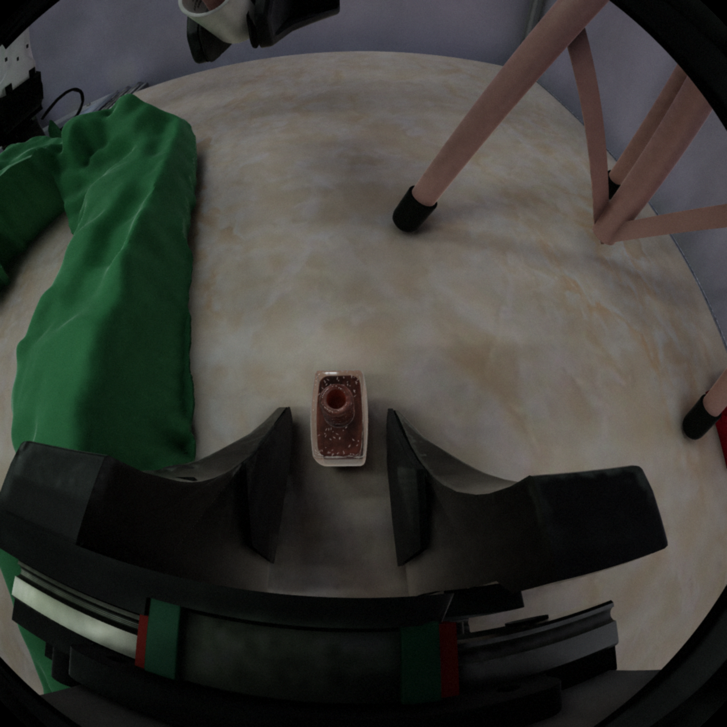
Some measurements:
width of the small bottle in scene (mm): 21
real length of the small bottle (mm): 37
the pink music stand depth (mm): 117
